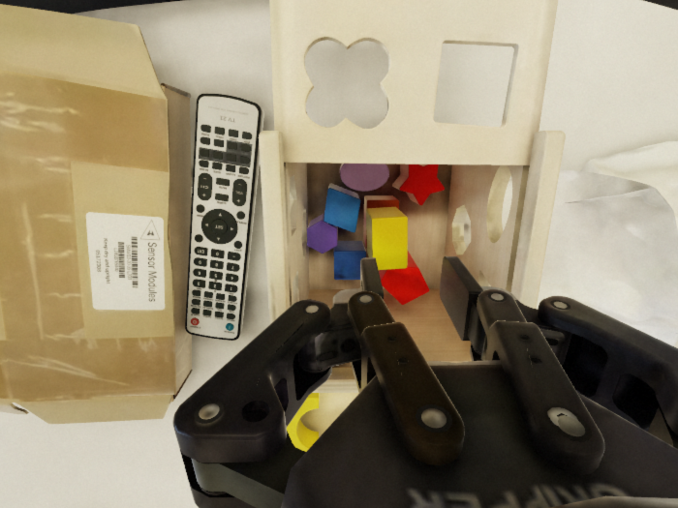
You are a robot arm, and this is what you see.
Is the spot at (201, 315) located more distant from the camera compared to the red star block seen at (417, 176)? Write 1 for yes and 0 for no. Answer: 1
From the camera, how far is the purple hexagon block seen at (327, 241)? Answer: 27.4 cm
Looking at this photo, is the yellow oblong block seen at (387, 237) or the remote control seen at (234, 190) farther from where the picture was taken? Answer: The remote control
Measure the remote control seen at (234, 190) to the red star block seen at (417, 176), straight line. Answer: 14.3 cm
